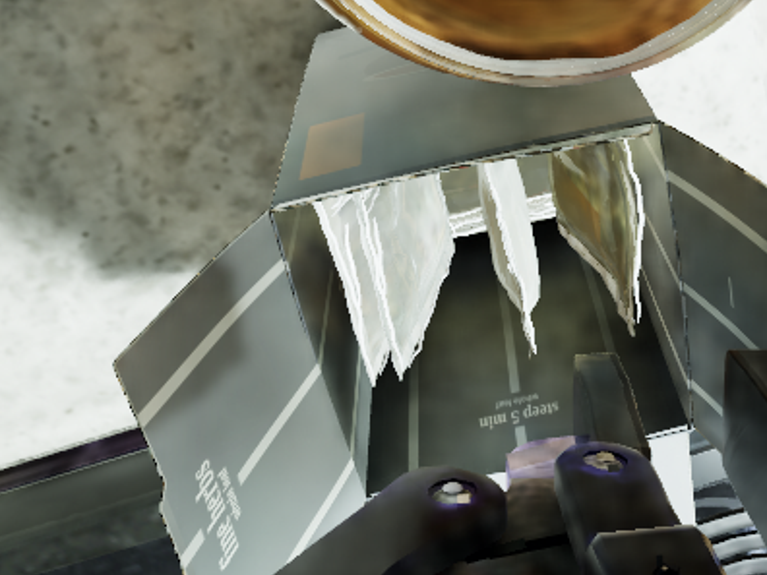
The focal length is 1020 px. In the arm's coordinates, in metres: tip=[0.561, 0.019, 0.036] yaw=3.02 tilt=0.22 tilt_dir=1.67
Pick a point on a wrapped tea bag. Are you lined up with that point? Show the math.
Wrapped tea bag: pixel (514, 273)
Spot straight below the gripper: (564, 121)
Offset right in the picture ≈ -0.017 m
Offset up in the picture ≈ -0.028 m
Picture right, in the arm's axes = (cos(yaw), sin(yaw)) = (cos(3.02), sin(3.02)) = (-0.993, 0.121)
Picture up, in the arm's axes = (-sin(yaw), cos(yaw)) = (-0.121, -0.993)
Move = offset right * picture right + offset up * picture up = -0.017 * (-0.993, 0.121) + (-0.028) * (-0.121, -0.993) = (0.020, 0.026) m
Goal = tip + move = (0.561, 0.019) + (0.020, 0.026) = (0.581, 0.045) m
Length of the move = sqrt(0.020^2 + 0.026^2) = 0.033 m
Lined up (within 0.02 m)? 0.033 >= 0.02, so no
